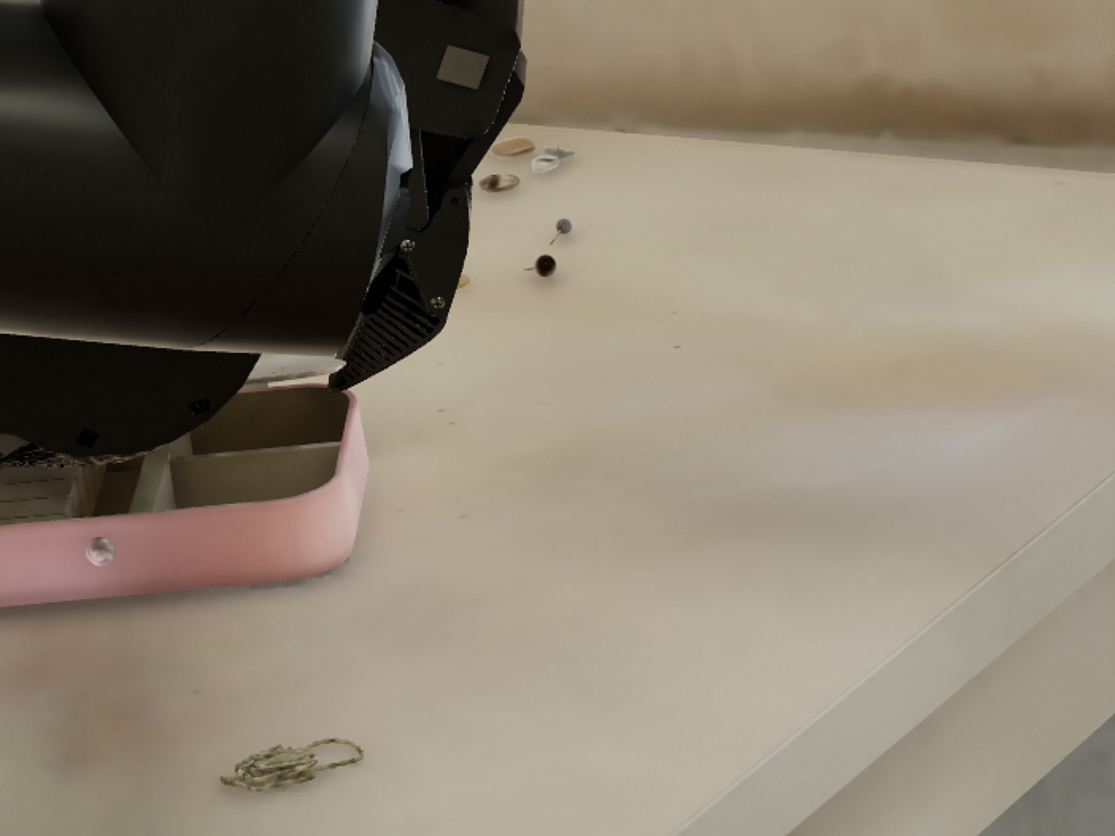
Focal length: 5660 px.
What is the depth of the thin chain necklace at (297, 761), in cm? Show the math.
Real size ≈ 4.5 cm
Opposite edges: (219, 778), (361, 748)
Size in the image = √((361 - 219)² + (778 - 748)²) = 145 px
Depth = focal length × real size / size in the image = 5660 × 4.5 / 145 = 175.7 cm
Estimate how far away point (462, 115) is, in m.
1.828
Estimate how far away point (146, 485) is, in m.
1.891
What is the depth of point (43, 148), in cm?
125.8
